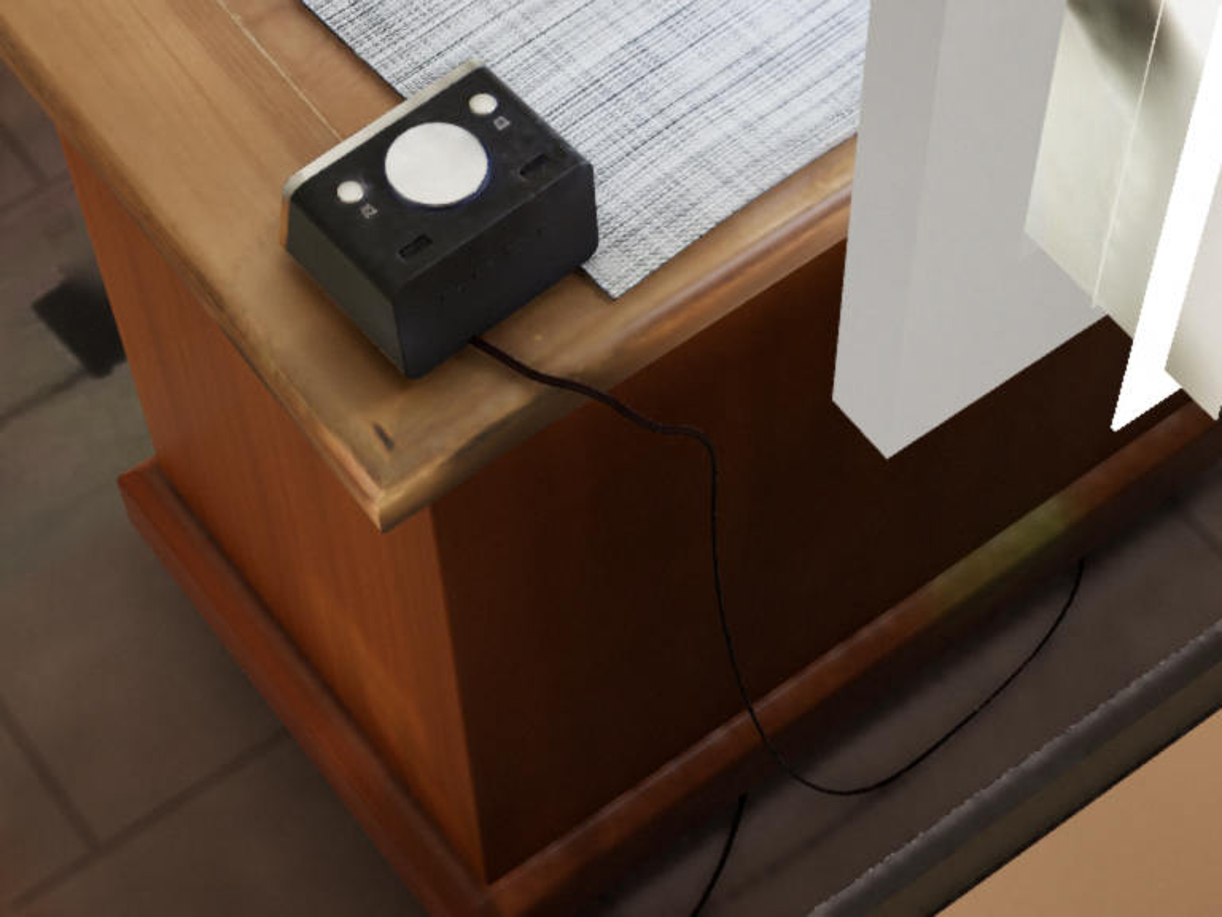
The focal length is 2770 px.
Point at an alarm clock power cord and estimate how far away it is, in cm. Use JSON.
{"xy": [651, 424], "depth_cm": 110.8}
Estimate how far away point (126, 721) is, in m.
1.721
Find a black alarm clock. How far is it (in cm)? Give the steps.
Location: (379, 234)
Opposite edges: (328, 295), (559, 134)
Span in pixels = √((559 - 328)² + (295 - 134)²) = 282 px
Actual span ≈ 11.1 cm
Depth = focal length · actual span / span in pixels = 2770 · 11.1 / 282 = 109.0 cm
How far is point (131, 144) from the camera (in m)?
1.151
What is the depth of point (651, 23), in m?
1.180
